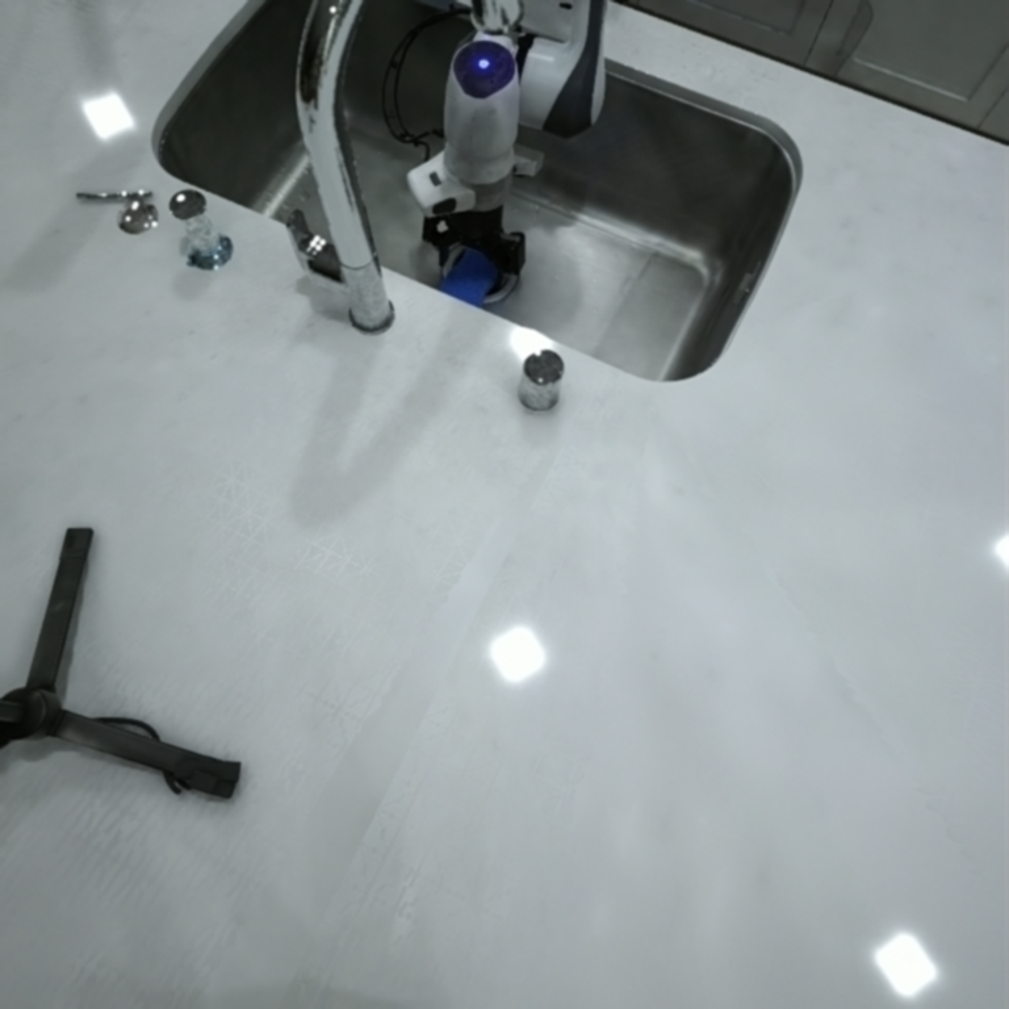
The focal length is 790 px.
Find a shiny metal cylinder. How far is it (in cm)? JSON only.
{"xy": [541, 364], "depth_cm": 79.3}
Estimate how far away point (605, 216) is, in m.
1.217
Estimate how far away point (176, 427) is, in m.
0.835
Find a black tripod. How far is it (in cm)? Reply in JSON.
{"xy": [19, 708], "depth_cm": 65.5}
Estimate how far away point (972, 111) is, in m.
2.025
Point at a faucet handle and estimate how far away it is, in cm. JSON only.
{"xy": [294, 225], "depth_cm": 78.4}
